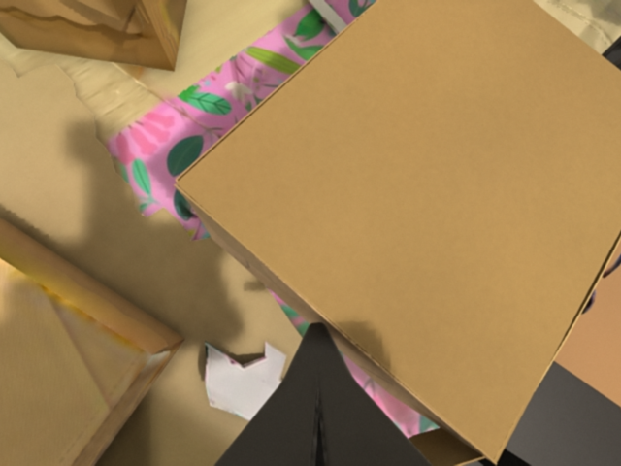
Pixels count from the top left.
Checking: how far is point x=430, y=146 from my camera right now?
10 cm

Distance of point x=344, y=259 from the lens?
9 cm

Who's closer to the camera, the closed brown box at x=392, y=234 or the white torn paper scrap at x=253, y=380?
the closed brown box

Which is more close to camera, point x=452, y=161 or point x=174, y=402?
point x=452, y=161

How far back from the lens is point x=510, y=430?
9 cm

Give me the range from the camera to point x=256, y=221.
9 cm

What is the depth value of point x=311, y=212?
9 cm

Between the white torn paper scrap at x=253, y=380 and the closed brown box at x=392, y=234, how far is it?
16 cm

